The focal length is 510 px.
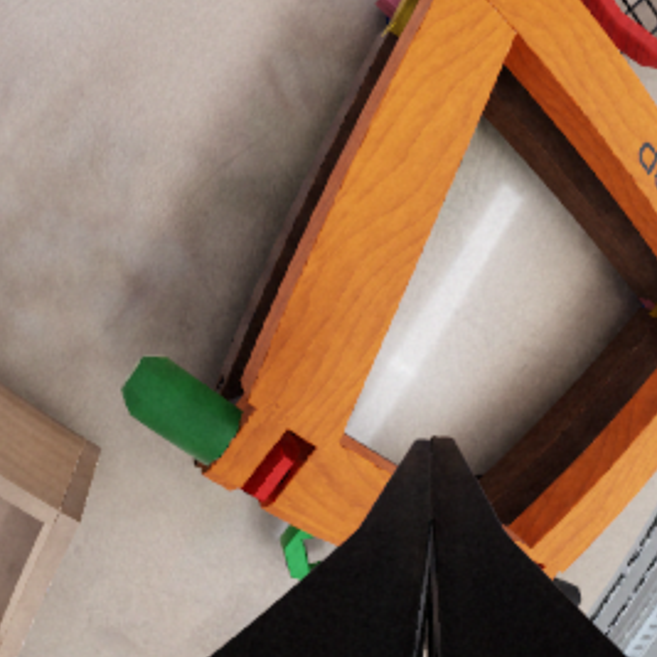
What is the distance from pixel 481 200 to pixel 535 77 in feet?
0.21

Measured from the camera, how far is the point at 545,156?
0.17 meters

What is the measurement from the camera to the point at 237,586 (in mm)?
191

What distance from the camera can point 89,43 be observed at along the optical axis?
0.14 meters

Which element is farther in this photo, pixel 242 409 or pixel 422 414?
pixel 422 414

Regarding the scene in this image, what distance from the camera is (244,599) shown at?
0.631 ft

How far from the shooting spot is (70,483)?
13.3 cm

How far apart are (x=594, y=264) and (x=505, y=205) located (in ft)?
0.19

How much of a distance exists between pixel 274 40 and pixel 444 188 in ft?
0.29

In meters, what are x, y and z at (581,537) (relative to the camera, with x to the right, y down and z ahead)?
(0.090, 0.082, 0.165)

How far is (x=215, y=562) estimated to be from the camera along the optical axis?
0.19 metres

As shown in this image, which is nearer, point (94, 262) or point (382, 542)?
point (382, 542)

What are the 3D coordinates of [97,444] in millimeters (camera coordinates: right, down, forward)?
(-81, 42, 166)

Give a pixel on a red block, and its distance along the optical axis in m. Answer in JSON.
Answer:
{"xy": [286, 444], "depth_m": 0.128}

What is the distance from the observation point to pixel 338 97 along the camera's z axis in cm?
16.6

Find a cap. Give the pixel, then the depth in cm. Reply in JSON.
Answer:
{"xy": [190, 417], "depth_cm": 11.8}

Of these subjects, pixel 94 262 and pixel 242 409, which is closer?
pixel 242 409

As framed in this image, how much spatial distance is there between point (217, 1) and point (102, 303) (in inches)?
4.29

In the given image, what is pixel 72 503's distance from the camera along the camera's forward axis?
125 millimetres
